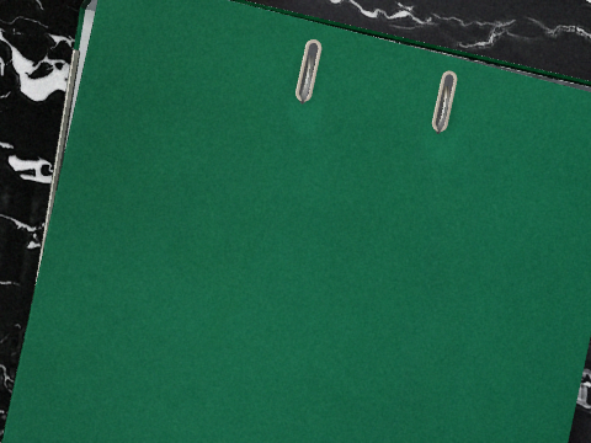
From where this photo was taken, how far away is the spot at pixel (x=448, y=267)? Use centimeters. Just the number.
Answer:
92.5
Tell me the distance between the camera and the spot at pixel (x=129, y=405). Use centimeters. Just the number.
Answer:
88.2
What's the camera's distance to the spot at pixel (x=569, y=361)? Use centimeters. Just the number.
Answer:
94.6
